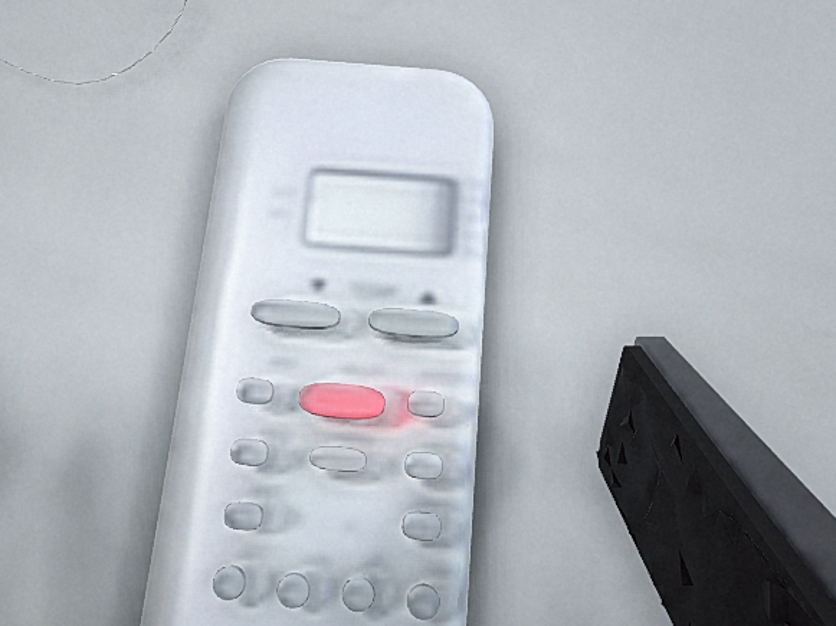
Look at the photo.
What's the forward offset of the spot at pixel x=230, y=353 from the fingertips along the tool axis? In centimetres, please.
~1.5 cm
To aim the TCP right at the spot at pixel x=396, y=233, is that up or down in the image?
up
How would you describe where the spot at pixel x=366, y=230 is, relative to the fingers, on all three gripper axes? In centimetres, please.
right 1.1 cm / up 1.7 cm / forward 3.0 cm
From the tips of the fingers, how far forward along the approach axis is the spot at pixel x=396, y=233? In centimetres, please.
~2.9 cm
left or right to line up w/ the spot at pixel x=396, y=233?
right
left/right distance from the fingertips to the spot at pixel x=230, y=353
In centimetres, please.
left 1.2 cm
